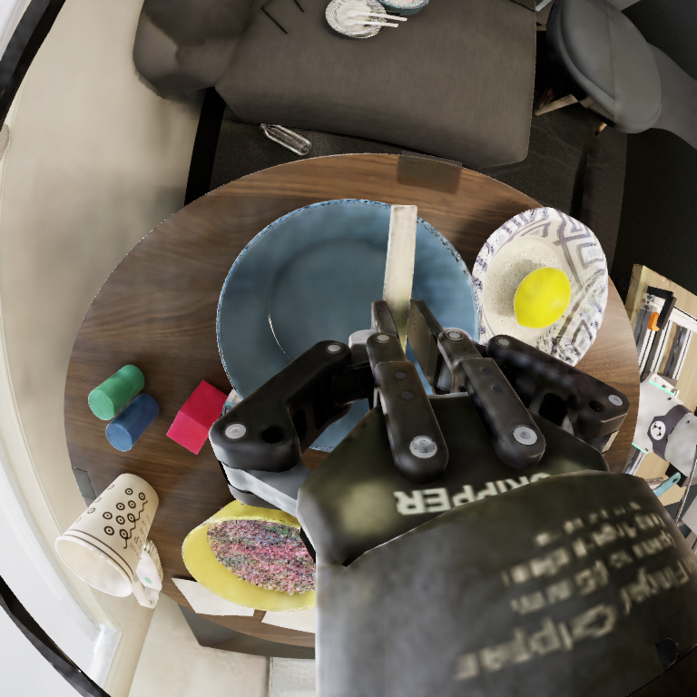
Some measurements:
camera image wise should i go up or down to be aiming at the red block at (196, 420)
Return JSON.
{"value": "down"}
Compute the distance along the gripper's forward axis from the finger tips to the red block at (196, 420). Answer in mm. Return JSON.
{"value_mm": 34}
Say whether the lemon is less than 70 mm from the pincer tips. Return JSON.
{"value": false}
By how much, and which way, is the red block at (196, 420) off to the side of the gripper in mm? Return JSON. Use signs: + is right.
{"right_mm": -138}
